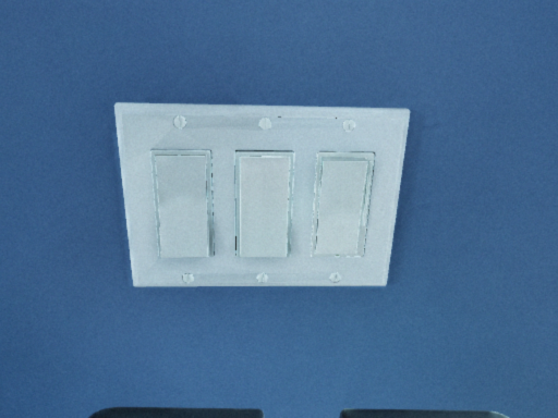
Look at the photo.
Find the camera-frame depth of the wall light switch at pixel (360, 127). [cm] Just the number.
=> 25.1
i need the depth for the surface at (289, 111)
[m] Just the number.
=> 0.247
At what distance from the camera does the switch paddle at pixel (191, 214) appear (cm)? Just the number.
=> 26.2
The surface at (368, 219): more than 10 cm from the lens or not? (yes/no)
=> yes
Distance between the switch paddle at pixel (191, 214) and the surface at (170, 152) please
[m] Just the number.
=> 0.038
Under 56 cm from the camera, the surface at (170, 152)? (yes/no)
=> yes
